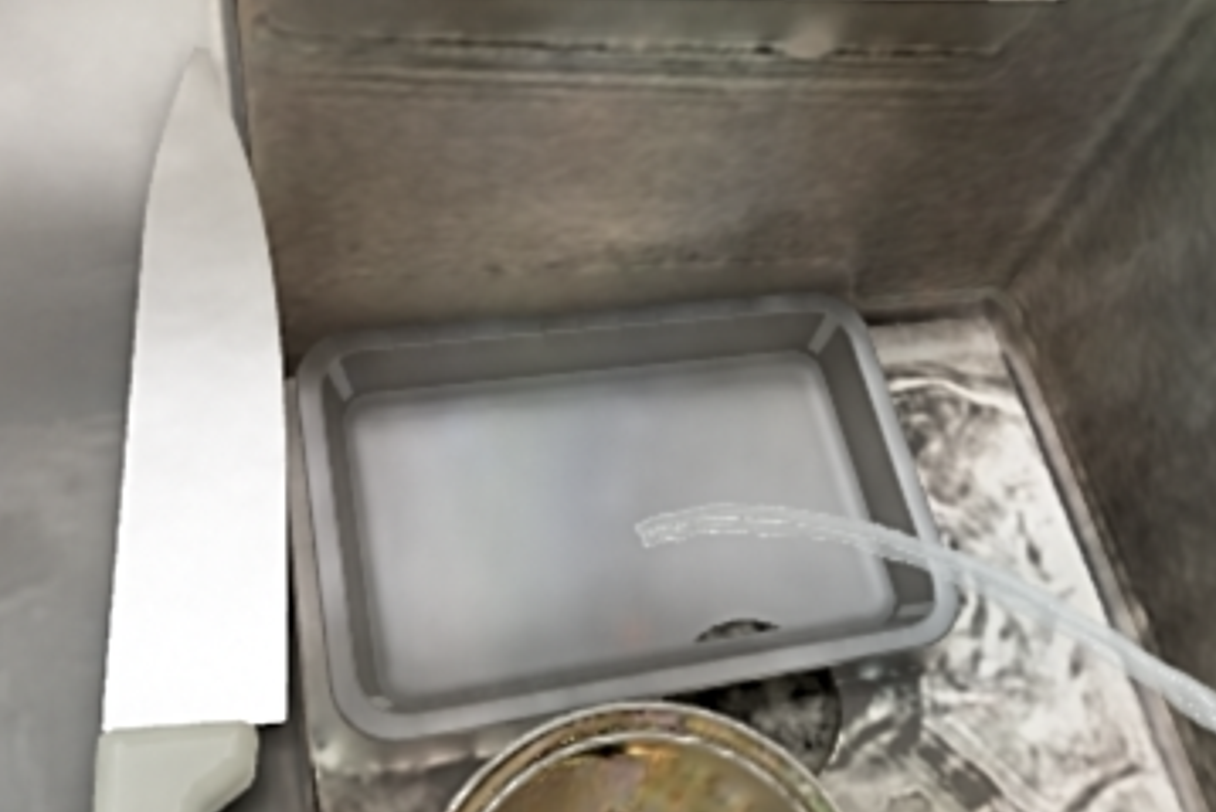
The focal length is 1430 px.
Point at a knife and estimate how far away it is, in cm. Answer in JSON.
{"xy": [212, 691], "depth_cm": 36.2}
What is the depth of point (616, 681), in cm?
65.9
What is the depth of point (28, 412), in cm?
40.1
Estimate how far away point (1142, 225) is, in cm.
74.6
